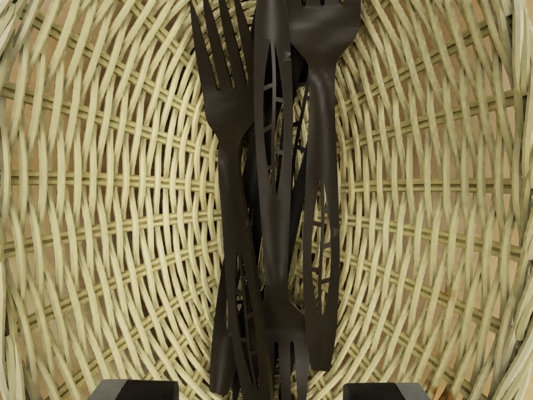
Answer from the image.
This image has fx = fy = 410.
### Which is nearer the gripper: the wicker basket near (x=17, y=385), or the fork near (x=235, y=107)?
That's the wicker basket.

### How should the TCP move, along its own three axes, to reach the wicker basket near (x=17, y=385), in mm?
Move the gripper 69 mm to the left, 11 mm down and 30 mm forward.

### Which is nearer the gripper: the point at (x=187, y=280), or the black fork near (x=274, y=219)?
That's the black fork near (x=274, y=219).

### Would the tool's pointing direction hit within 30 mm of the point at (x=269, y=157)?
no

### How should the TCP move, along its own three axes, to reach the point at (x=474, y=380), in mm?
Using the gripper's own axes, the move from the fingertips to the point at (x=474, y=380) is 68 mm to the right, 18 mm down and 43 mm forward.

